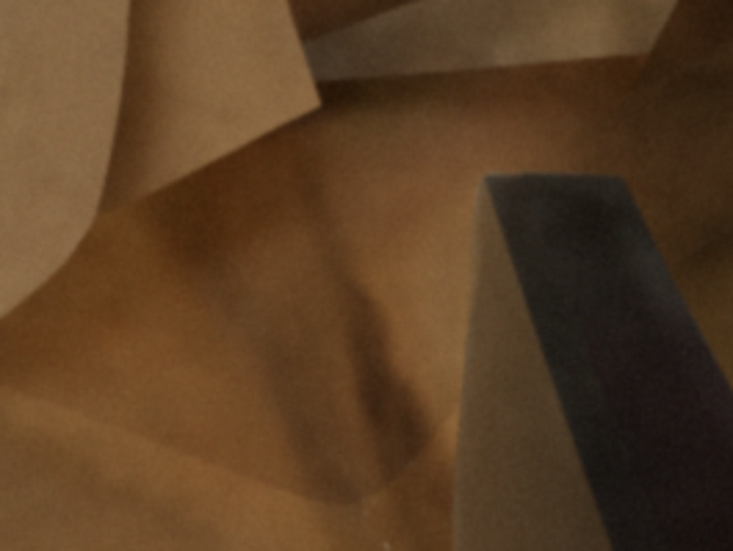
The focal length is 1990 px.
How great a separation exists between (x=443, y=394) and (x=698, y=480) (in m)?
0.217

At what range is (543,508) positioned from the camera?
2.99 inches

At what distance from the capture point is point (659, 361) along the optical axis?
7.5 centimetres

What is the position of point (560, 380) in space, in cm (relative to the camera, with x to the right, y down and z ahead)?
(0.7, 0.4, 7.4)

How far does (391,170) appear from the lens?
31.7 centimetres

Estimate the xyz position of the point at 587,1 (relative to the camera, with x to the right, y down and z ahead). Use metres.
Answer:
(0.028, -0.034, 0.253)

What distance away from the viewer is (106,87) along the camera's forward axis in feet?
0.779

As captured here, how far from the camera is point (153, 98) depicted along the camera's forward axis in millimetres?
272

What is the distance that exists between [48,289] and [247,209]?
4.7 cm

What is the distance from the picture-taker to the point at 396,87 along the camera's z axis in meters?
0.327

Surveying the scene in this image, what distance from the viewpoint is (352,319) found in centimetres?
30.8

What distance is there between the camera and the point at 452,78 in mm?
317

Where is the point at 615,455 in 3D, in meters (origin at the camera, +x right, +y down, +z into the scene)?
(0.008, 0.006, 0.069)

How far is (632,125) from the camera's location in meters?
0.248
